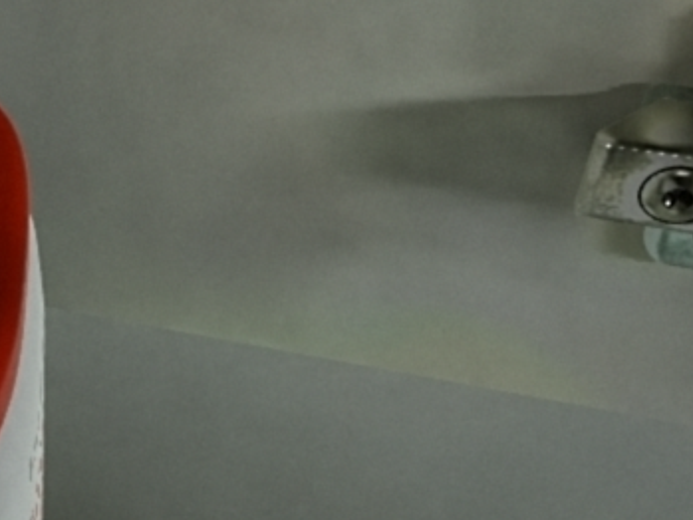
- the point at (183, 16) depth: 23.4 centimetres
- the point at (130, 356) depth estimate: 27.7 centimetres
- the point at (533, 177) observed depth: 25.0 centimetres
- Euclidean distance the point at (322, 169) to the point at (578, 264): 4.6 centimetres
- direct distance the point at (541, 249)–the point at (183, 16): 7.3 centimetres
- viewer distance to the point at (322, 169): 25.3 centimetres
